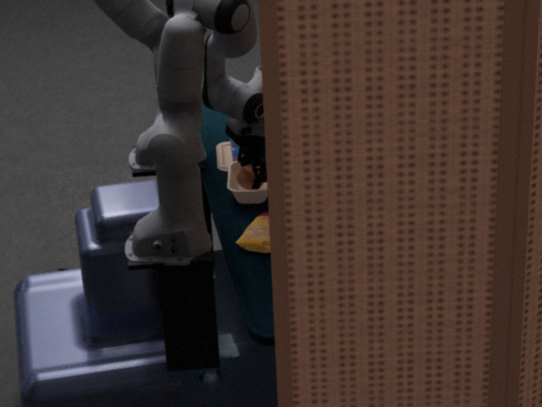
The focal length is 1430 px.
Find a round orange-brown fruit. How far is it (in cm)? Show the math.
Pixel: (245, 181)
Opposite edges: (245, 165), (245, 189)
Size in the image = 189 - 165 = 24 px
True size ≈ 6.4 cm
Depth = focal length * true size / size in the image = 1430 * 6.4 / 24 = 381.3 cm
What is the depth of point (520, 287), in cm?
297.2
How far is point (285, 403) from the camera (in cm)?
308.8
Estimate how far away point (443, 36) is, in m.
2.688
